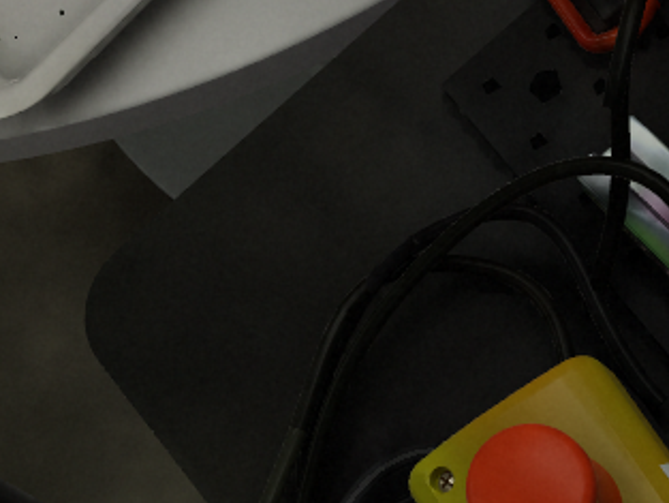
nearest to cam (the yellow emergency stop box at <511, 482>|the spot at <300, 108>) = the yellow emergency stop box at <511, 482>
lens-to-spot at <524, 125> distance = 122 centimeters
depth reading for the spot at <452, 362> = 122 centimeters
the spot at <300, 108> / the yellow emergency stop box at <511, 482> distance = 21 centimeters
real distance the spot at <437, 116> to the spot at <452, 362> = 8 centimeters
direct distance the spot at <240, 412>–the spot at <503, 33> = 15 centimeters
